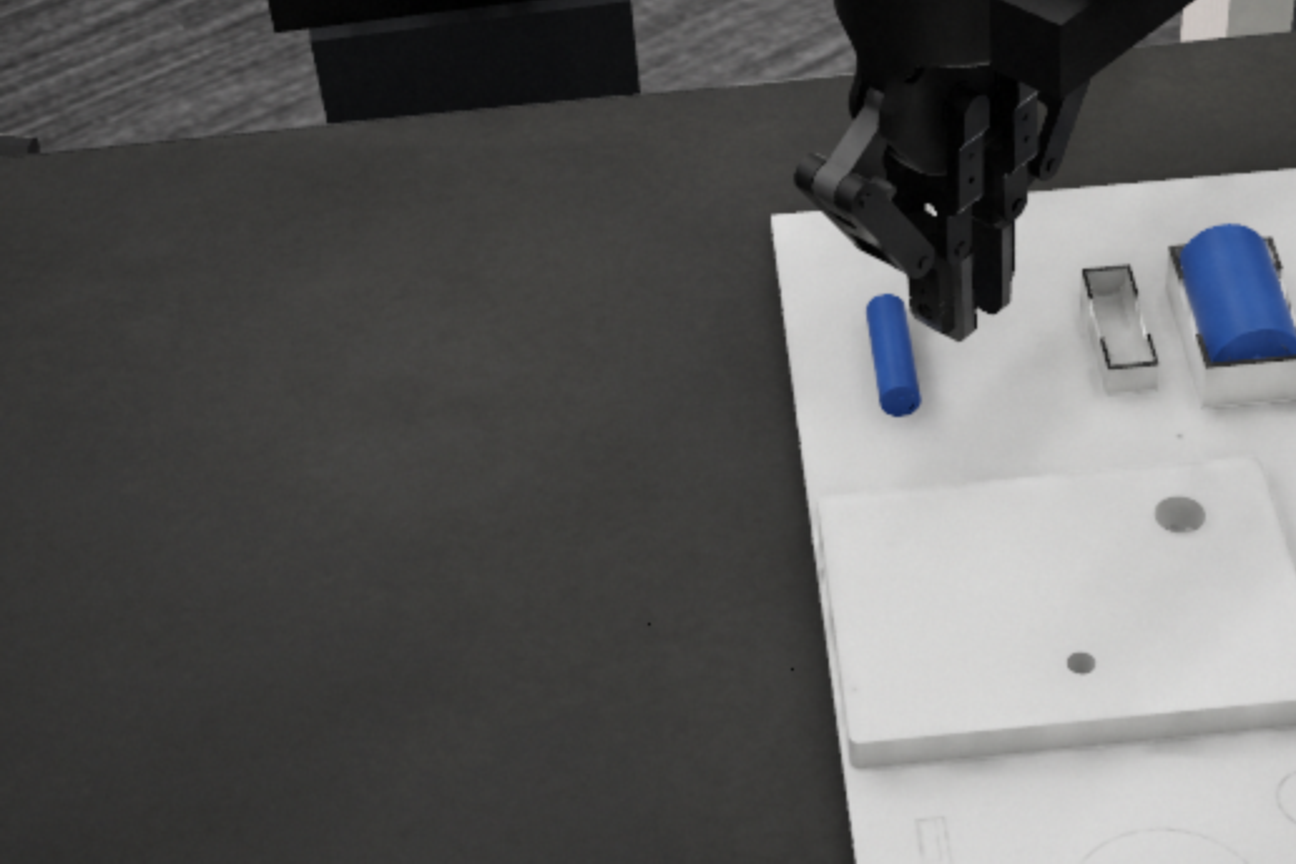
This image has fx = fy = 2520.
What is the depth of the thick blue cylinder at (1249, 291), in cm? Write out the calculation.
Actual size: about 3.3 cm
Edge pixels: (1193, 312), (1280, 281)
Size in pixels = sqrt((1280 - 1193)^2 + (312 - 281)^2) = 92 px
Distance from the camera = focal length * actual size / size in pixels = 2520 * 3.3 / 92 = 90.4 cm
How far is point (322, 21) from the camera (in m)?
1.097
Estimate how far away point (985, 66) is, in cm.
79.0
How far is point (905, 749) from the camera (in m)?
0.775
